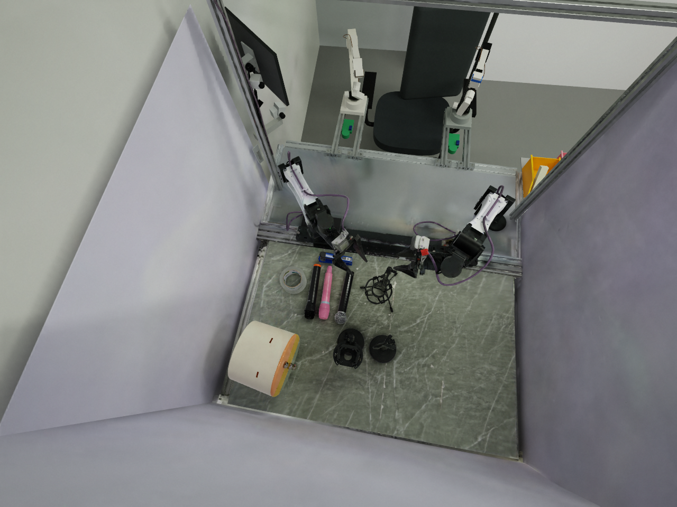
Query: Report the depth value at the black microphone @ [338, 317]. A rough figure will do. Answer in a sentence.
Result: Seen from the camera, the black microphone @ [338, 317] lies at a depth of 4 feet.
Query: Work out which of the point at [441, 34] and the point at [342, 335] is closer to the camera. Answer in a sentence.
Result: Looking at the point at [441, 34] and the point at [342, 335], the camera sits closer to the point at [342, 335].
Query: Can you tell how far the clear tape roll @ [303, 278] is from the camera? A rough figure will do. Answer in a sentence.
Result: The camera depth at the clear tape roll @ [303, 278] is 5 feet.
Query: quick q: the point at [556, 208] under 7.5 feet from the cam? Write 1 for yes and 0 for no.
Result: 1
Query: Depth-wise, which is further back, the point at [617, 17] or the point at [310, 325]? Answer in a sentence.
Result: Between the point at [310, 325] and the point at [617, 17], the one that lies farther from the camera is the point at [310, 325].
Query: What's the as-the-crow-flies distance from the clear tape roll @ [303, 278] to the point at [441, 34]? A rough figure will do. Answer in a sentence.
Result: The clear tape roll @ [303, 278] and the point at [441, 34] are 5 feet apart.
